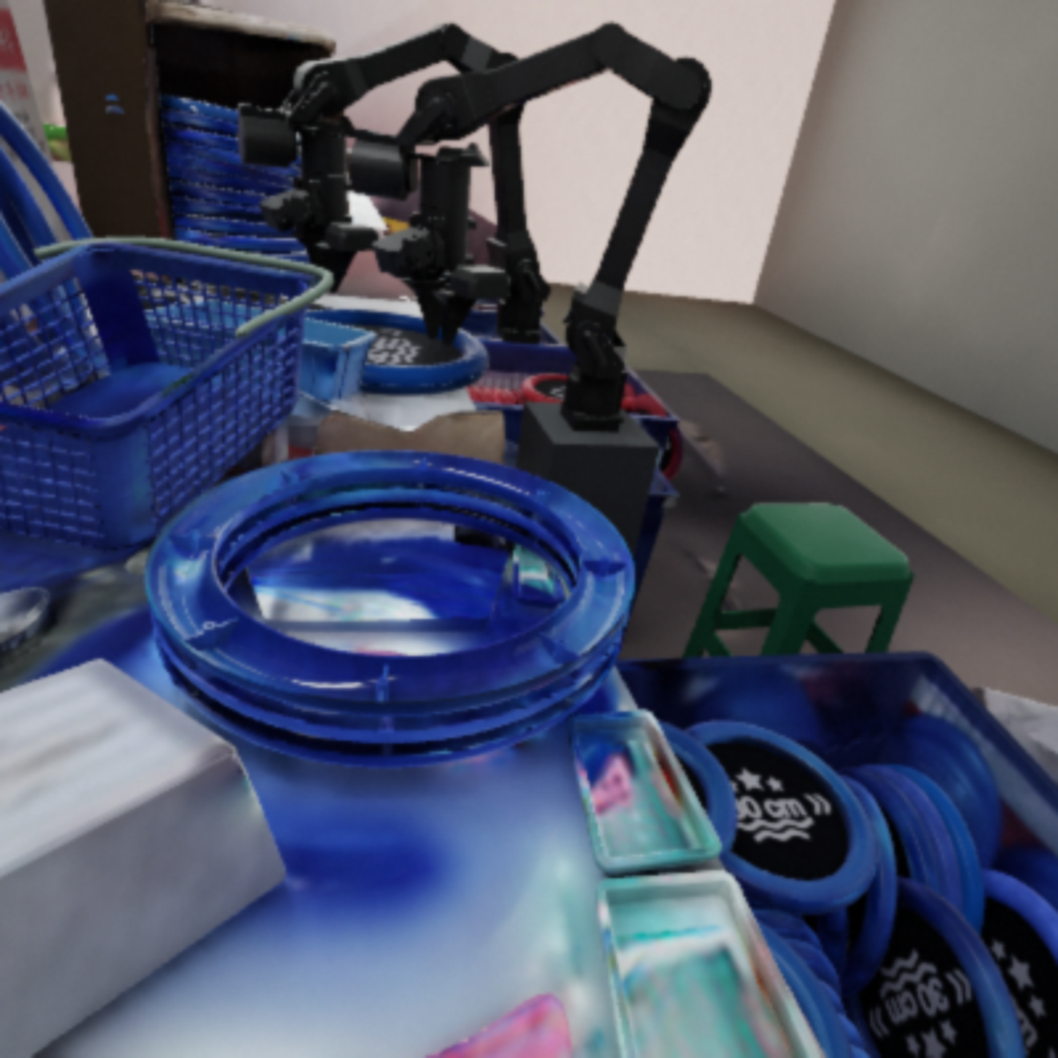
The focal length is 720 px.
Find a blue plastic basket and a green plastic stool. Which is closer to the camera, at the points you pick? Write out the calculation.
Blue plastic basket: at (130, 458), depth ~ 47.5 cm
Green plastic stool: at (831, 543), depth ~ 139.5 cm
Compare the depths: 47.5 < 139.5
Closer: blue plastic basket
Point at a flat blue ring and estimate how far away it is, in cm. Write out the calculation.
Position in the image: (178, 601)
Edges: (145, 583), (634, 583)
Apparent span = 634 - 145 = 489 px
True span ~ 30.3 cm
Depth = focal length * true span / apparent span = 720 * 30.3 / 489 = 44.6 cm
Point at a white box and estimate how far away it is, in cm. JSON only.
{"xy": [83, 805], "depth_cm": 25.6}
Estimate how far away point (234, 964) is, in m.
0.300
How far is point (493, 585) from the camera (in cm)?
54.7
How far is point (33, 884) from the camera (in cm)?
24.1
